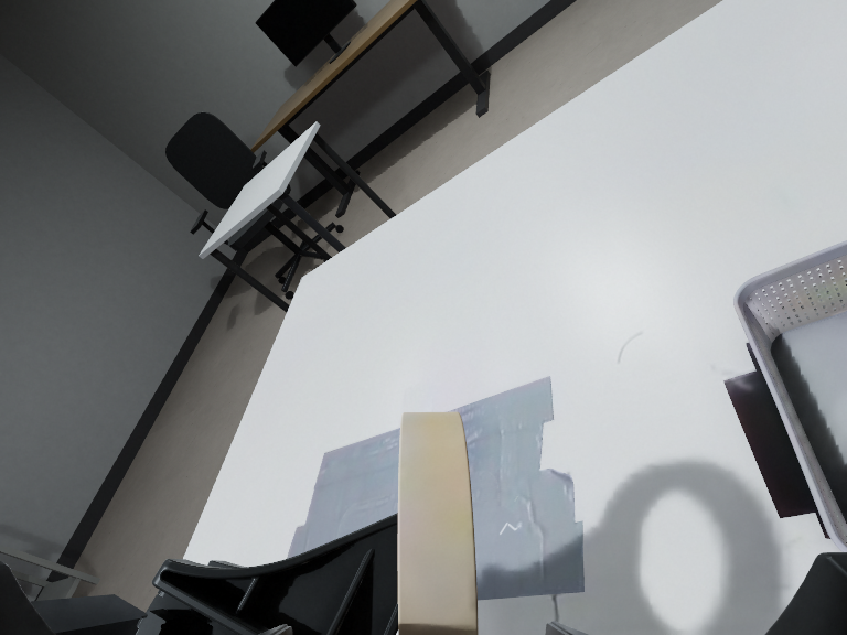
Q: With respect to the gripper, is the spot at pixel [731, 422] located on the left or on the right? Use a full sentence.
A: Relative to the gripper, the spot at pixel [731, 422] is on the right.
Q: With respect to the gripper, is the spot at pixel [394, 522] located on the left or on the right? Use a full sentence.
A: Relative to the gripper, the spot at pixel [394, 522] is on the left.
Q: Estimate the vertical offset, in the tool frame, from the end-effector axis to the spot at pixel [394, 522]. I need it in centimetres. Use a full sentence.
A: The TCP, moving up or down in the end effector's frame to center on the spot at pixel [394, 522], needs to go 3.5 centimetres down.
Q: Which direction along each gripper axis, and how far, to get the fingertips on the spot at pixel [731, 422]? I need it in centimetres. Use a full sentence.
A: In the end effector's own frame, reaching the spot at pixel [731, 422] takes a move of 21.2 centimetres to the right, 4.8 centimetres down and 19.7 centimetres forward.
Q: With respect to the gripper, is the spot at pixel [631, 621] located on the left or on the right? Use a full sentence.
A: Relative to the gripper, the spot at pixel [631, 621] is on the right.
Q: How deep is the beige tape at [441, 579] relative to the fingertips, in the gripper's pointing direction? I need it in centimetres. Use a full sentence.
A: The beige tape at [441, 579] lies ahead of the gripper tips, along the gripper axis, by 1.5 centimetres.
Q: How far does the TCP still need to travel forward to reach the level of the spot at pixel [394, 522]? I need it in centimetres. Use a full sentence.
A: Ignoring sideways offset, the spot at pixel [394, 522] is ahead of the fingertips along the tool axis by 8.8 centimetres.
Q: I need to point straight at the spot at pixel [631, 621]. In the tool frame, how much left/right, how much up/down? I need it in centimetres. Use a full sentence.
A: The alignment correction needed for the spot at pixel [631, 621] in gripper coordinates is 13.0 centimetres to the right and 14.7 centimetres down.
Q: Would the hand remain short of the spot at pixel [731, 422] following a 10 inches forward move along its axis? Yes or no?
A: No
